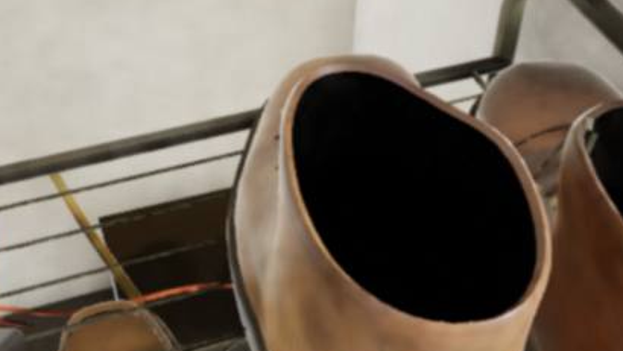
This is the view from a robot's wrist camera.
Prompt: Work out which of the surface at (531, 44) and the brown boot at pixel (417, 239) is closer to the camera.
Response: The brown boot at pixel (417, 239).

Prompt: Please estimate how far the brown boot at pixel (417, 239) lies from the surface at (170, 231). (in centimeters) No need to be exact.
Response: Around 50 centimetres.

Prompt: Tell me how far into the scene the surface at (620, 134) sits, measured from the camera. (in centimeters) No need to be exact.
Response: Around 28 centimetres.

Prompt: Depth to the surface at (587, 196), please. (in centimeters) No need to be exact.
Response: Around 23 centimetres.

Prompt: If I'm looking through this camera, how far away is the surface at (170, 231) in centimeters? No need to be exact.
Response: Around 87 centimetres.

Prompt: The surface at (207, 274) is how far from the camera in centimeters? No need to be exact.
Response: Around 89 centimetres.

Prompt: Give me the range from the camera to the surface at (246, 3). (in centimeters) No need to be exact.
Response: Around 78 centimetres.

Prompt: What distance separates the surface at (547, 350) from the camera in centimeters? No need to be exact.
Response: Around 29 centimetres.

